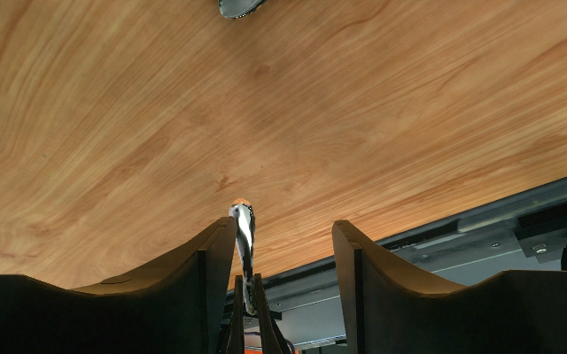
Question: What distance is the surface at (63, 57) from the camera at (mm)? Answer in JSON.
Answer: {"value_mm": 157}

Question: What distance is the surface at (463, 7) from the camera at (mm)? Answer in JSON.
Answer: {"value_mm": 149}

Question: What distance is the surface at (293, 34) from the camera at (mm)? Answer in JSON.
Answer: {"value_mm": 154}

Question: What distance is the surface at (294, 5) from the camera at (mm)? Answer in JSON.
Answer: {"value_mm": 143}

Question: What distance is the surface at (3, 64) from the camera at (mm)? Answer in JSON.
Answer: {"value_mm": 158}

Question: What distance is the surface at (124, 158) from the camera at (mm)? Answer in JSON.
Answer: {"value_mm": 223}

